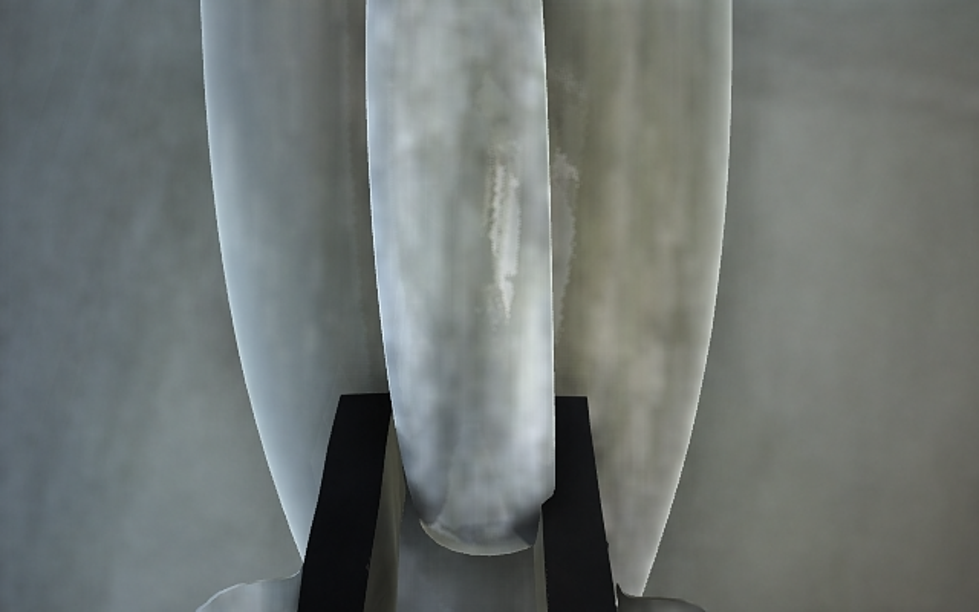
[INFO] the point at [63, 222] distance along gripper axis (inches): 3
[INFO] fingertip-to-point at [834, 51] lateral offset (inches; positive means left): -3
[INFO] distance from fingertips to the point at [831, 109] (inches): 5
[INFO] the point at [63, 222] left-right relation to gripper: left
